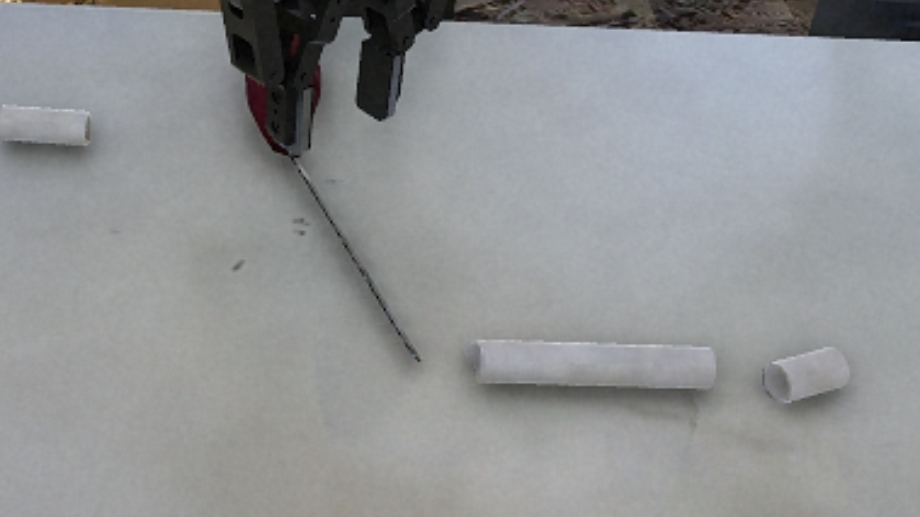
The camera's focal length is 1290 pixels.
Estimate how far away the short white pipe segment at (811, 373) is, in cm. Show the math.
Physical span ≈ 3.8 cm
Endpoints: (765, 386), (846, 364)
Span in the image = √((846 − 765)² + (386 − 364)²) = 84 px
Distance from the camera = focal length × physical span ÷ span in the image = 1290 × 3.8 ÷ 84 = 58.4 cm
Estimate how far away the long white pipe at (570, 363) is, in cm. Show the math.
Physical span ≈ 11.2 cm
Endpoints: (468, 360), (715, 368)
Span in the image = √((715 − 468)² + (368 − 360)²) = 247 px
Distance from the camera = focal length × physical span ÷ span in the image = 1290 × 11.2 ÷ 247 = 58.5 cm
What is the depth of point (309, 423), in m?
0.563
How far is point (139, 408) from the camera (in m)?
0.563
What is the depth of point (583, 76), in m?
0.834
